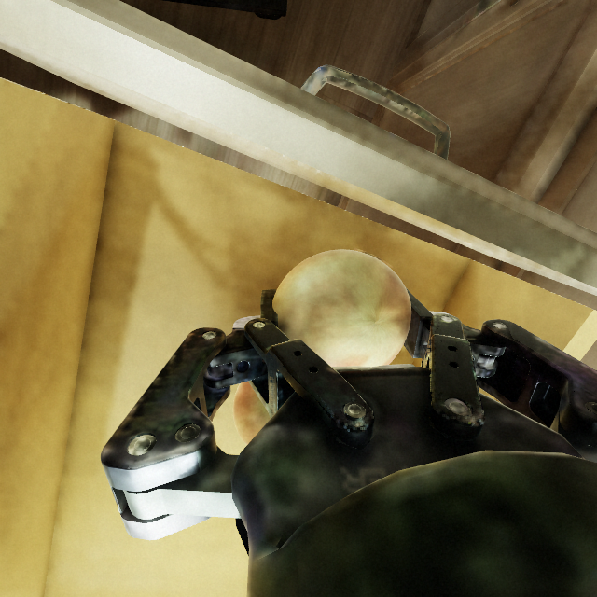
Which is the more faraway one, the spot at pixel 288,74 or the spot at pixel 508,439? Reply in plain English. Farther: the spot at pixel 288,74
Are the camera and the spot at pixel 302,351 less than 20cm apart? Yes
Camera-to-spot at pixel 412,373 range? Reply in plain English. It's roughly 9.7cm from the lens.
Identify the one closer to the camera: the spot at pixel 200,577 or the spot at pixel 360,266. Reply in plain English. It's the spot at pixel 360,266.
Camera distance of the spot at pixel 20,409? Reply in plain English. About 15.5cm.
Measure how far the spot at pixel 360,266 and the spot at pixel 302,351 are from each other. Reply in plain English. Approximately 5.5cm.
